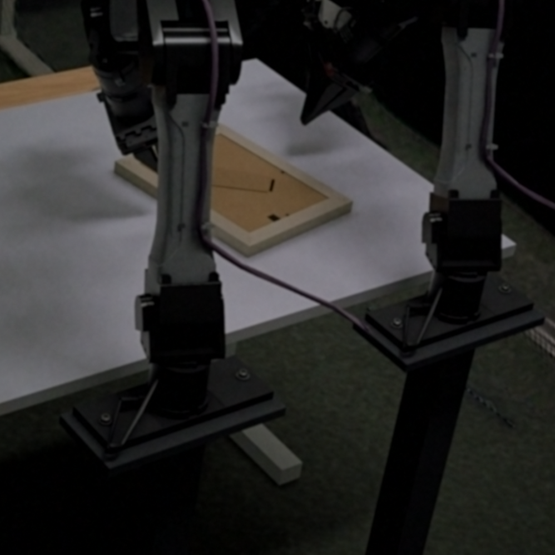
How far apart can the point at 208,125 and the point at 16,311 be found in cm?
38.4

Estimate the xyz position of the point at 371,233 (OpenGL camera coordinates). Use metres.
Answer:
(0.121, 0.057, -2.190)

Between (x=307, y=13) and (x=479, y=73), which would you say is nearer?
(x=479, y=73)

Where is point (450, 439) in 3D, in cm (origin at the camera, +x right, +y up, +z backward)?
(21.6, -20.2, -212.5)

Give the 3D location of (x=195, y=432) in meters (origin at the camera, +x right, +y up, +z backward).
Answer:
(-0.086, -0.162, -1.782)

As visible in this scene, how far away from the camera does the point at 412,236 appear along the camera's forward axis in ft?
7.21

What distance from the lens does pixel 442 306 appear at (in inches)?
78.82

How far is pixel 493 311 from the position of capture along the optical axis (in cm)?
204.0

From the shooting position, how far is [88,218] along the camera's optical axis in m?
2.12

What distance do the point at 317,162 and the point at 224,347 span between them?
615mm

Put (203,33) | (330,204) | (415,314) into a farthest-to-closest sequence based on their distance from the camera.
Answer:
(330,204)
(415,314)
(203,33)

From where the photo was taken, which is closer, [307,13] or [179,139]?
[179,139]

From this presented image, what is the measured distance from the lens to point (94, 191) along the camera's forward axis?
217.6cm

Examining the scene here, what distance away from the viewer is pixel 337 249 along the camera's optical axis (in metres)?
2.15

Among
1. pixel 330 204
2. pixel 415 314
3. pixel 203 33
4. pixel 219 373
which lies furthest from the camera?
pixel 330 204

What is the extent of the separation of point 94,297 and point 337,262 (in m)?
0.32

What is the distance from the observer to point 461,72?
6.357ft

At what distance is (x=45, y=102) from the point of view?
235.7 cm

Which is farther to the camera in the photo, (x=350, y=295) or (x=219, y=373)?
(x=350, y=295)

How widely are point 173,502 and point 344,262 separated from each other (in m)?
0.43

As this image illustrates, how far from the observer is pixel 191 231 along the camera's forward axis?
1.72 m

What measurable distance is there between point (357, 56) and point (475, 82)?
0.33 metres

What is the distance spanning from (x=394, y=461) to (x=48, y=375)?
0.51m
